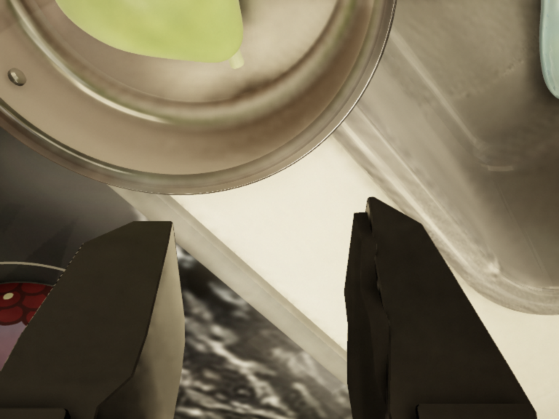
Does the surface at (9, 416) fall at a range of less than 9 cm from the camera? Reply YES or NO. -> YES
How far are the surface at (537, 164) and the surface at (9, 416) from each other (centimetres)? Number only. -> 22.3
How far back from the surface at (163, 361) is the surface at (460, 240) along the optical axis (centimetres)? Number only. -> 10.0
What's the camera's distance to the surface at (39, 380) (centimetres)? Number only. -> 6.8
